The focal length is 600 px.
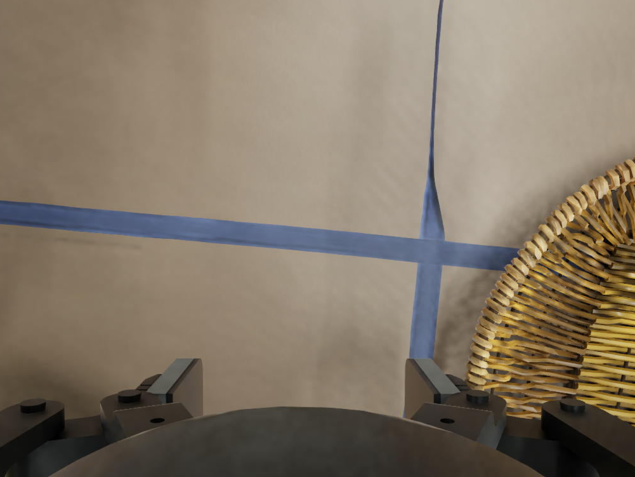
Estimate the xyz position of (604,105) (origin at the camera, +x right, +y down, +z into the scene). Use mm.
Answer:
(119, -55, 252)

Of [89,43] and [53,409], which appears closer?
[53,409]

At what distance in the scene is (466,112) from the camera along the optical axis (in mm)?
252

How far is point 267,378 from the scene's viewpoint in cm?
25.8

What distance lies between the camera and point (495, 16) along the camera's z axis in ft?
0.82

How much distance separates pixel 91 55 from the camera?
0.25m

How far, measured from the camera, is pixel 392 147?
0.830 ft

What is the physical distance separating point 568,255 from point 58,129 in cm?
21.3

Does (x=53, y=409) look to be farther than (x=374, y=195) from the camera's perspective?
No

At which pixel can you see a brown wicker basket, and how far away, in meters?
(622, 260), 0.243 meters

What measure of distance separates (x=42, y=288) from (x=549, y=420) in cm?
21.4

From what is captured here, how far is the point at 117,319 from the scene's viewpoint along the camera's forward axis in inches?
10.12

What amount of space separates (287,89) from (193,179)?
0.180ft

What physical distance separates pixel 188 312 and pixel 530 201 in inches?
5.99

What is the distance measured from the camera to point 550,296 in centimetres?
23.8

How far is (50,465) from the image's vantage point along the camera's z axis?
0.12m

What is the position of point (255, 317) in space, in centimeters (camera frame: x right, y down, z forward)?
(-2.6, 3.4, 25.7)
